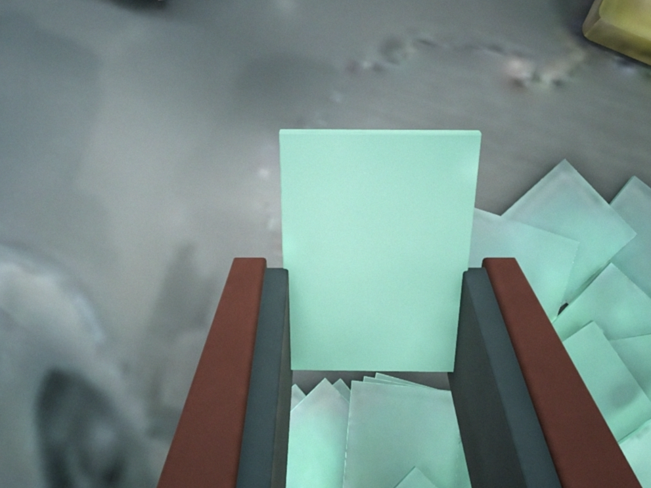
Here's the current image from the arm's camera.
Say the depth of the green spacer near (374, 301). Measure in mm. Don't use digits.
eighty-eight millimetres
How far off is pixel (356, 382) from whoever took this picture in mm? Don't use digits.
one hundred fifty-one millimetres
Guess how far pixel (422, 420) is from the lens. Measure in mm. Don't use digits.
one hundred fifty millimetres
